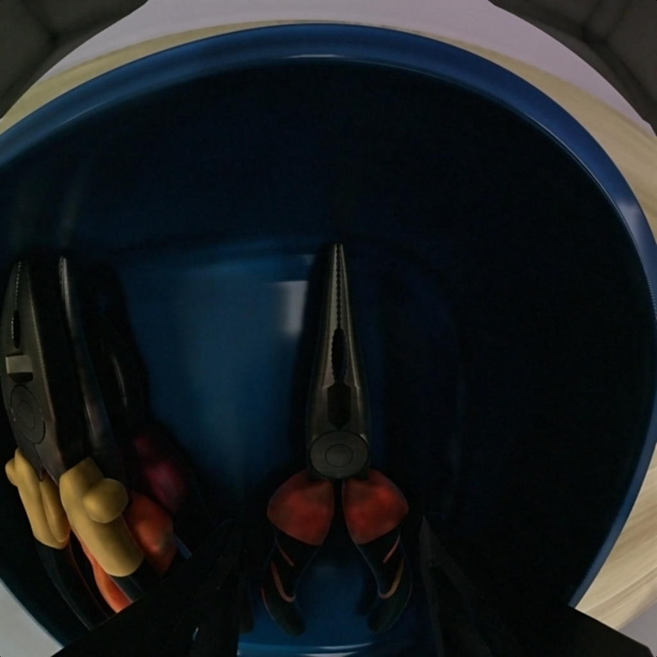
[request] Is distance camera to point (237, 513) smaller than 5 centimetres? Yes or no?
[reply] No
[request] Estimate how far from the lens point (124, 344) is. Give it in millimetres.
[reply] 79 millimetres
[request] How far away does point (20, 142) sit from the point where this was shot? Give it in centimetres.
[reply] 2.2 centimetres
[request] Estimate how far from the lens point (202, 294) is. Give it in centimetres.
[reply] 8.2 centimetres
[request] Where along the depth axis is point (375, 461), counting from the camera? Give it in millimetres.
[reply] 91 millimetres
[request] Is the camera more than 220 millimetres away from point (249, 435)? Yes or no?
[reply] No
